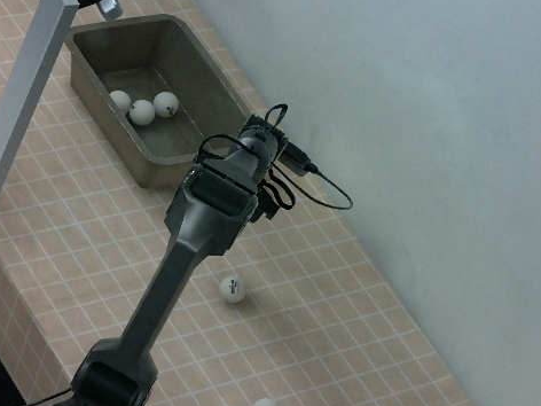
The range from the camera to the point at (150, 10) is 3.87 m.
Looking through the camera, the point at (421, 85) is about 3.48 m away.
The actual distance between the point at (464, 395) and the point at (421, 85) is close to 0.47 m.
